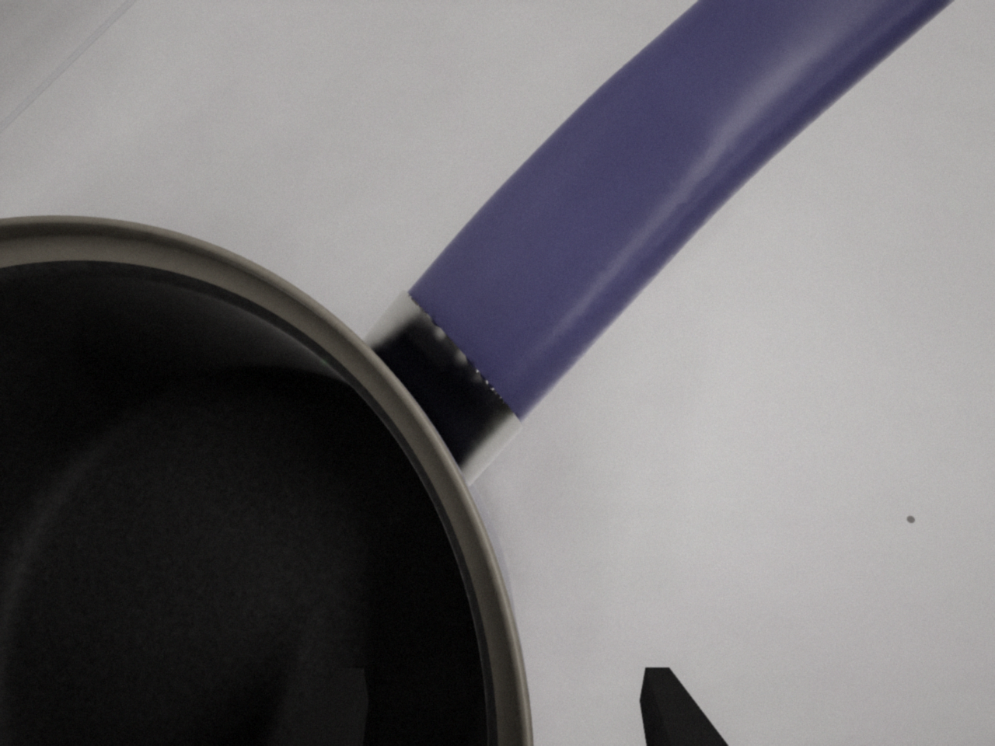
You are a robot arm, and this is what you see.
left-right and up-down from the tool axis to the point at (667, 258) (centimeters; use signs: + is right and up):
[2.8, 6.2]
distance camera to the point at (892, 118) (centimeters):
18.8
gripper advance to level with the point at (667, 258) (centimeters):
3.5
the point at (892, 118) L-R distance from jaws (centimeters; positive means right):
13.0
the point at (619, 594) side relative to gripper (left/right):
right
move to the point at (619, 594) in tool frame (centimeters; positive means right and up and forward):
[3.4, -4.3, 5.7]
